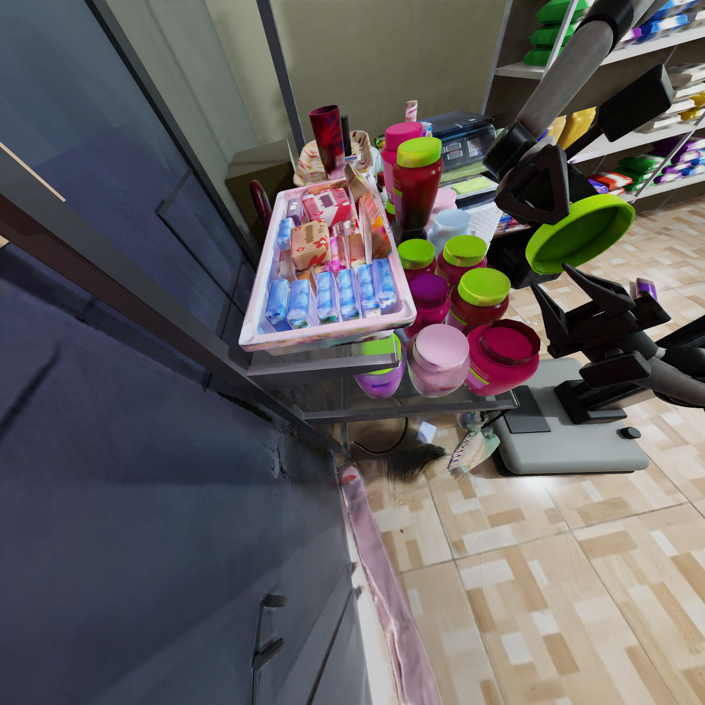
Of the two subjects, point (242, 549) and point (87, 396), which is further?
point (242, 549)

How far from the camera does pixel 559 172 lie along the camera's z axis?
22.6cm

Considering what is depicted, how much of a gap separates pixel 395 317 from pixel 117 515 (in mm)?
304

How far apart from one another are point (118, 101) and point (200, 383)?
417 mm

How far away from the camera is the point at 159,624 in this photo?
18.3 cm

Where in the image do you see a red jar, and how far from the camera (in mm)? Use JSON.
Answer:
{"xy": [417, 212], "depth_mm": 481}

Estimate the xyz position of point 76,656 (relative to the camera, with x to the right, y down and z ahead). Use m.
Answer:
(-0.181, 0.200, 0.137)

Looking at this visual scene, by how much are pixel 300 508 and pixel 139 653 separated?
38.2cm

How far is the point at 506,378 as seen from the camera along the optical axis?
0.337 meters

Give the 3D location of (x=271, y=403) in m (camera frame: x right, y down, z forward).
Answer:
(-0.145, 0.091, 0.373)

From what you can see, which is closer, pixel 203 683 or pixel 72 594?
pixel 72 594

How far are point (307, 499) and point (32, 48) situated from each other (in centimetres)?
81.5

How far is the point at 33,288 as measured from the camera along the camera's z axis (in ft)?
0.535

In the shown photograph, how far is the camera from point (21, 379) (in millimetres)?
145

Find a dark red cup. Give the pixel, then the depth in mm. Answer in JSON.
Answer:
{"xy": [325, 131], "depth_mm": 491}

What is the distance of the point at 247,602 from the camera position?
0.282 m

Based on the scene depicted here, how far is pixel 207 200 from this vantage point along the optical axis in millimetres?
474

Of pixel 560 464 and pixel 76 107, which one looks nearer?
pixel 76 107

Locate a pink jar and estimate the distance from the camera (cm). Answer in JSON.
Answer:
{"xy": [497, 365], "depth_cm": 34.0}

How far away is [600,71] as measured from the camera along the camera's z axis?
99.4cm
